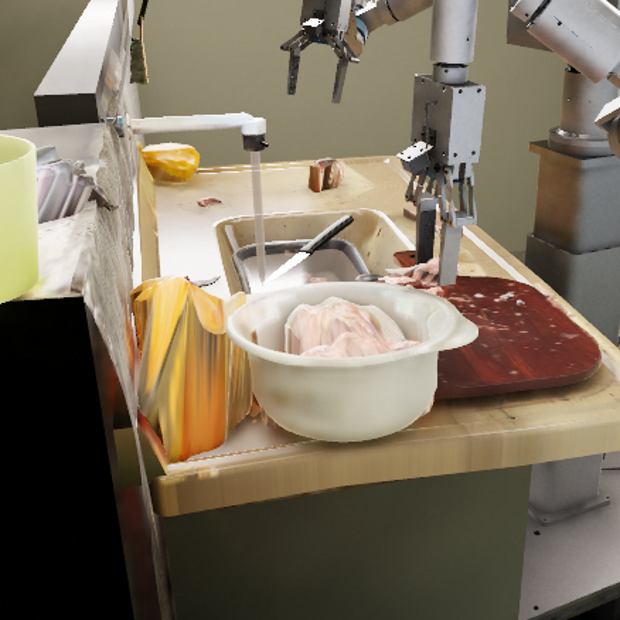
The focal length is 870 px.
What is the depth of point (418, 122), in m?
0.970
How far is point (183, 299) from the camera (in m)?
0.936
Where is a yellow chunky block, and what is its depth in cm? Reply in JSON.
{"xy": [166, 164], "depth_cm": 187.3}
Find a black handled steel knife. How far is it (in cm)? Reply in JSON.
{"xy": [319, 242], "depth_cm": 162.8}
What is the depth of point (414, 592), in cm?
117.2
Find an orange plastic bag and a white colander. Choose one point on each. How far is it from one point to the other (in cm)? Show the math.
Orange plastic bag: pixel (210, 375), depth ≈ 93.4 cm
White colander: pixel (337, 412), depth ≈ 89.9 cm
Gap in the image plane ≈ 14.2 cm
Depth gap = 93.4 - 89.9 = 3.5 cm
Distance = √(gap in the image plane² + depth gap²) = √(14.2² + 3.5²) = 14.6 cm
